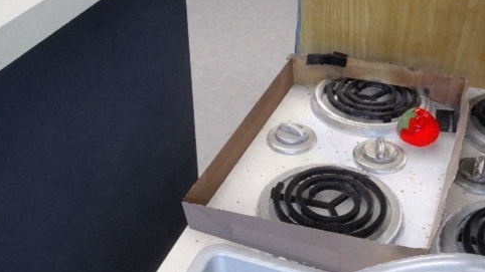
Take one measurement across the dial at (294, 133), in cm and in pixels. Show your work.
Actual span ≈ 3.4 cm
Edge pixels: (275, 133), (307, 133)
Span in the image = 307 - 275 = 32 px
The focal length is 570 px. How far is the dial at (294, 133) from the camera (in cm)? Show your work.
Distance = focal length * actual span / span in the image = 570 * 3.4 / 32 = 60.6 cm
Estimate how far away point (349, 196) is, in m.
0.534
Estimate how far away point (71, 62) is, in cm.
55.5
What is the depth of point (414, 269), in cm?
24.6
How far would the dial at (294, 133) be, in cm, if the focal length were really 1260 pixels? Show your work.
Distance = focal length * actual span / span in the image = 1260 * 3.4 / 32 = 133.9 cm
